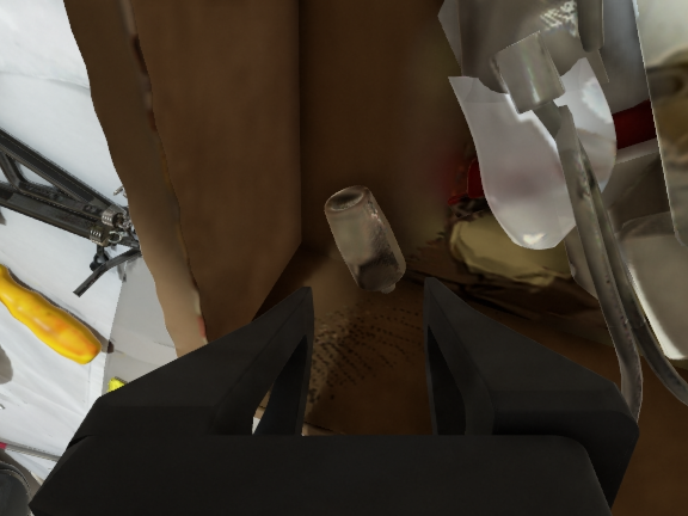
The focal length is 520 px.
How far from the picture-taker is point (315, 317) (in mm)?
177

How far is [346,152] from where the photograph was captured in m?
0.162

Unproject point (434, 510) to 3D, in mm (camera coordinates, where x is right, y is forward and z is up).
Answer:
(11, 61, -30)

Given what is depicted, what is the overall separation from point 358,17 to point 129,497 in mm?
117

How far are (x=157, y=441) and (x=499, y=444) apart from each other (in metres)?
0.045

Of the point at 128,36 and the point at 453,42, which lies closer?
the point at 128,36

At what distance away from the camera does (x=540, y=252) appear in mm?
161

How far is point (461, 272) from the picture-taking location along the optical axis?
17.9 cm

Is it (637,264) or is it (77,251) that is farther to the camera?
(77,251)

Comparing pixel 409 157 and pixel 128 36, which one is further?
pixel 409 157

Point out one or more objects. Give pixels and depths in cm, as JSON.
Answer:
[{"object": "small cylinder", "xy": [358, 217], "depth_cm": 15.8}, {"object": "yellow screwdriver", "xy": [73, 348], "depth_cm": 29.4}]

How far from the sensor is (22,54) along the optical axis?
0.185 m

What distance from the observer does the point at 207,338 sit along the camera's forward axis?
0.143m

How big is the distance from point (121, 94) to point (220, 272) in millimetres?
55

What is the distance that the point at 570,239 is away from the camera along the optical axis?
14.3 centimetres

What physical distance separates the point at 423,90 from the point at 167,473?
112 mm

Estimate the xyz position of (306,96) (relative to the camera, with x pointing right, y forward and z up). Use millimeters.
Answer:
(-11, 154, 48)

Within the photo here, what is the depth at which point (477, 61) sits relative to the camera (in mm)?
104
